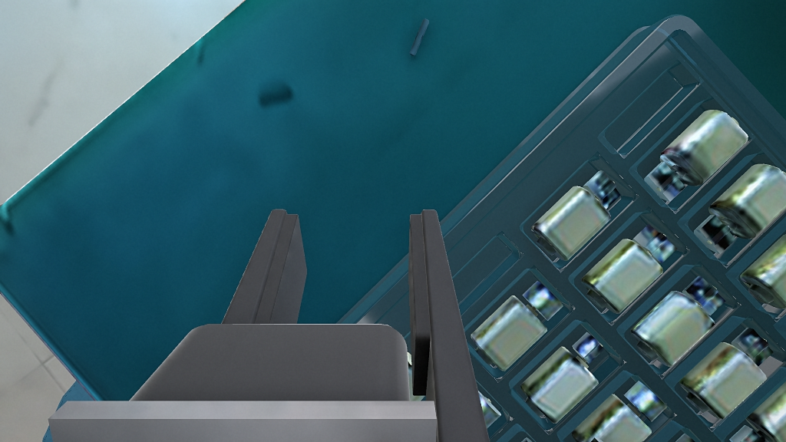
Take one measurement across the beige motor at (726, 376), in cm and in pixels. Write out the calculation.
True span ≈ 4.0 cm
Opposite edges: (694, 406), (766, 340)
Span in pixels = √((766 - 694)² + (406 - 340)²) = 98 px
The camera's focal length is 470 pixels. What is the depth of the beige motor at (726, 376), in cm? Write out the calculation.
Distance from the camera = focal length × true span / span in pixels = 470 × 4.0 / 98 = 19.2 cm
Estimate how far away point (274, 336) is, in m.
0.047
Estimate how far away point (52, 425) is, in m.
0.033
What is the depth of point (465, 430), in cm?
7.8
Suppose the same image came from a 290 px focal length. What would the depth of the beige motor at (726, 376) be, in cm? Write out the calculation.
Distance from the camera = focal length × true span / span in pixels = 290 × 4.0 / 98 = 11.8 cm
